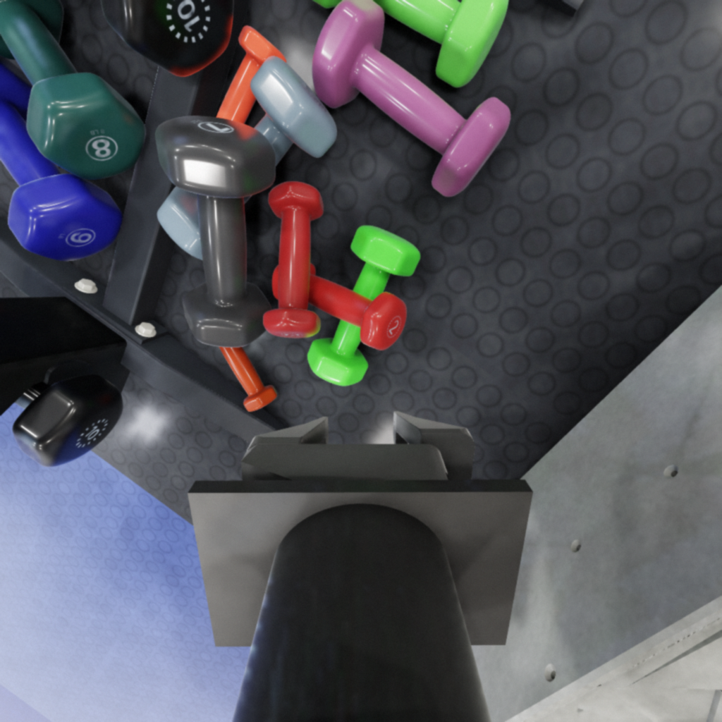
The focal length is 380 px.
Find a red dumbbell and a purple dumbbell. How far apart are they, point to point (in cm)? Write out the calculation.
Red dumbbell: at (292, 206), depth ≈ 35.6 cm
Purple dumbbell: at (438, 123), depth ≈ 30.1 cm
Offset in the image plane ≈ 13.3 cm
Depth offset = 35.6 - 30.1 = 5.5 cm
Straight-line distance = sqrt(offset in the image plane^2 + depth offset^2) = sqrt(13.3^2 + 5.5^2) = 14.4 cm
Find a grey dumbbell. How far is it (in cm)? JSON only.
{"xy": [241, 168], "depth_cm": 27.5}
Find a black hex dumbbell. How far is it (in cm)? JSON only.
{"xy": [72, 431], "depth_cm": 35.2}
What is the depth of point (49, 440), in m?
0.340
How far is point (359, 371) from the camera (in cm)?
39.8
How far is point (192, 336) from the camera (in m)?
0.487
